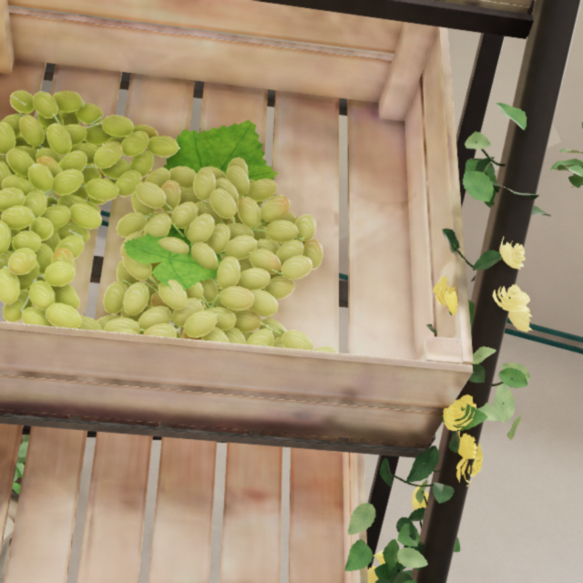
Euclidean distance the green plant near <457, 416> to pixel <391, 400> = 0.05 m
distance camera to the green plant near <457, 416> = 0.80 m
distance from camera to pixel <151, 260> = 0.84 m
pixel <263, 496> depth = 1.13 m
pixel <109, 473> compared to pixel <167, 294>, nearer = Pixel <167, 294>
